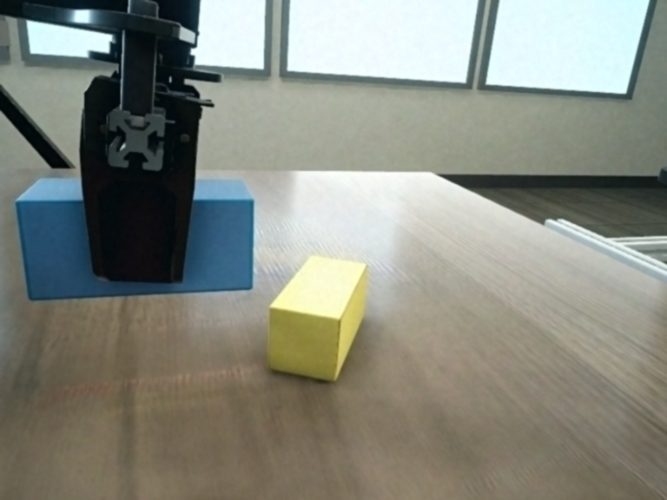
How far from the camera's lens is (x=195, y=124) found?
0.400 ft

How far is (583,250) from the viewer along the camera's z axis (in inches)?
15.34

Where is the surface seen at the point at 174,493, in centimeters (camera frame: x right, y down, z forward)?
(-4.5, 6.9, 15.1)

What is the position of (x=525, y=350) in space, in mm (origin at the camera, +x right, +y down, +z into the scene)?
(88, 46, 243)

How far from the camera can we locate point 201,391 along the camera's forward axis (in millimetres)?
197

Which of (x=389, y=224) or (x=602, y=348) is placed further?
(x=389, y=224)

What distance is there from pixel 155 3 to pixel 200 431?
13.2 centimetres

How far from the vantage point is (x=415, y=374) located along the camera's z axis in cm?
21.8

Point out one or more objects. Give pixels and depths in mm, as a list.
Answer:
- yellow cuboid (332, 292): 219 mm

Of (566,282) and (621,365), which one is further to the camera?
(566,282)

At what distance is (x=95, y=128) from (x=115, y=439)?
10.4 cm

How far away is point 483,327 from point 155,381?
155 mm

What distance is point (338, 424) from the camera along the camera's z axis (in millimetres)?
184

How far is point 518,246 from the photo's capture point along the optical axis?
38.8 cm

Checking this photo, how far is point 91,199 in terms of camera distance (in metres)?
0.123

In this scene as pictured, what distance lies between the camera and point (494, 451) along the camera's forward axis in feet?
0.581

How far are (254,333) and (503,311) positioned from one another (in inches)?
5.22

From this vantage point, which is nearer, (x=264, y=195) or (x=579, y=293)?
(x=579, y=293)
